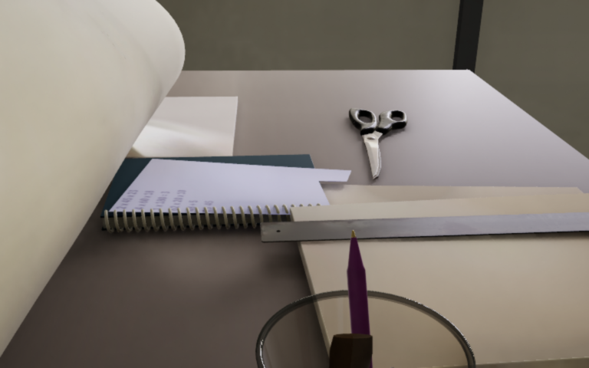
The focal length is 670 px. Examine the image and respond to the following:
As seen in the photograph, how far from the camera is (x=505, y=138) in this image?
0.879 metres

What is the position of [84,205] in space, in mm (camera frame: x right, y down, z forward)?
(-147, 15, 473)

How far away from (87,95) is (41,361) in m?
0.183

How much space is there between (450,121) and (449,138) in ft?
0.239

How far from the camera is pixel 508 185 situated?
2.409 feet

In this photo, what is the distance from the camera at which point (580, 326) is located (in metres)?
0.457

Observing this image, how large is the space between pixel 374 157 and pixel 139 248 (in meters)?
0.314

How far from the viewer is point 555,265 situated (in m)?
0.533

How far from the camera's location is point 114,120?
532 mm

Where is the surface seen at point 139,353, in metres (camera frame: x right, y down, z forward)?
(-0.105, 0.115, 0.458)

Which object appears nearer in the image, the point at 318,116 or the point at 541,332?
the point at 541,332

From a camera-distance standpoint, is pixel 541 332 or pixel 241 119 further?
pixel 241 119

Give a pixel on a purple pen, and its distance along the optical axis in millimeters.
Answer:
(359, 324), 301 millimeters

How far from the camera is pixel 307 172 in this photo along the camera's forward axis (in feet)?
2.349

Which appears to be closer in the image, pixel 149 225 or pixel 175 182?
pixel 149 225

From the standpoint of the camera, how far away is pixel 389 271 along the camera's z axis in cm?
52.0

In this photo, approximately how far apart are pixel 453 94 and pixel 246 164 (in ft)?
1.525

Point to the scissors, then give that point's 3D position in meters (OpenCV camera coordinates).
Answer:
[375, 161], at (0.093, -0.026, 0.777)

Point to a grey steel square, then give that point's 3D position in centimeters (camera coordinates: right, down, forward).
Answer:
(343, 229), at (4.2, 3.9, 57.9)

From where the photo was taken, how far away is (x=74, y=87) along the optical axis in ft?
1.481
